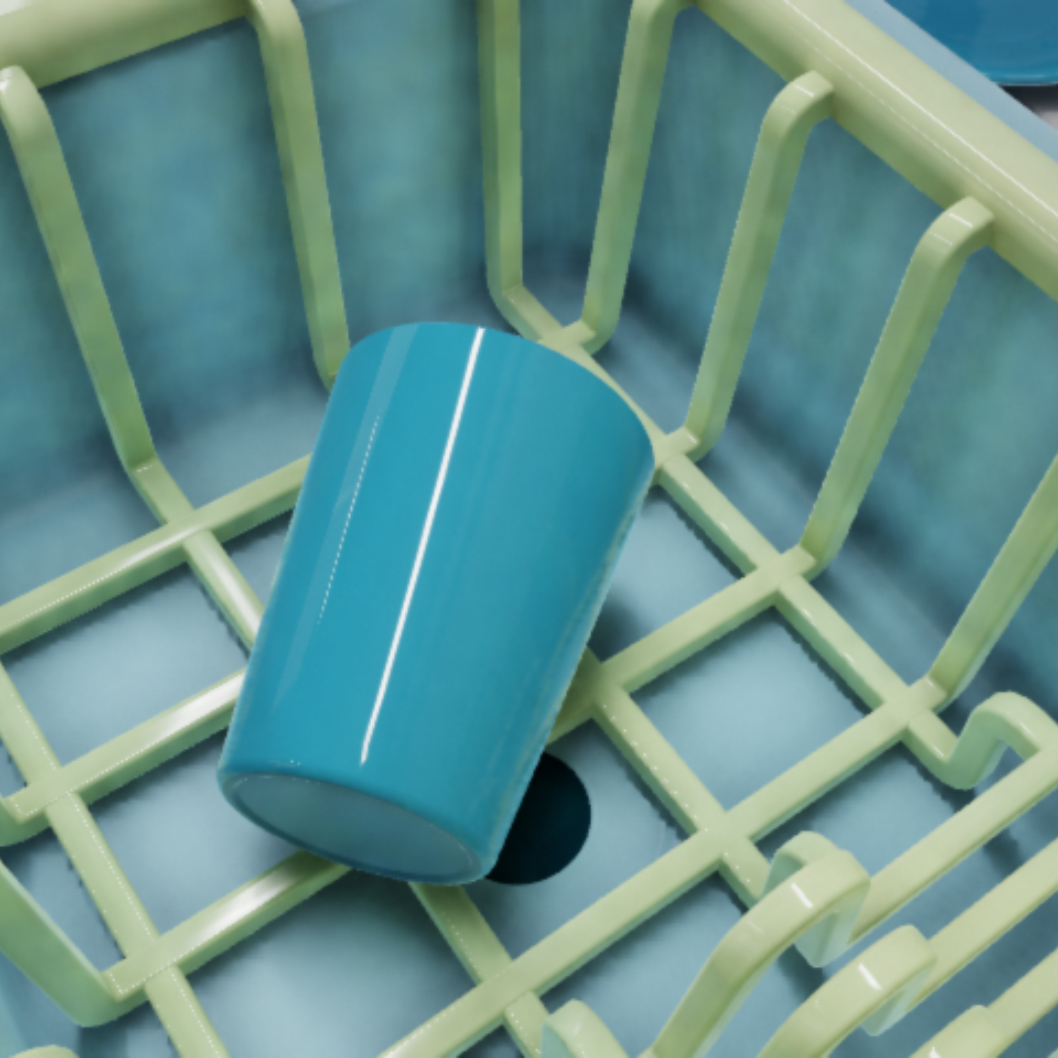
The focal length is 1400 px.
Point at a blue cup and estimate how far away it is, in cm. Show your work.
Location: (413, 479)
Endpoints: (347, 866), (524, 337)
Size in pixels = √((524 - 347)² + (866 - 337)²) = 558 px
Real size ≈ 6.2 cm
Distance = focal length · real size / size in pixels = 1400 · 6.2 / 558 = 15.6 cm
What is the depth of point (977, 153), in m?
0.149
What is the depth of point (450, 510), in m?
0.146
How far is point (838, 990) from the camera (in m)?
0.112
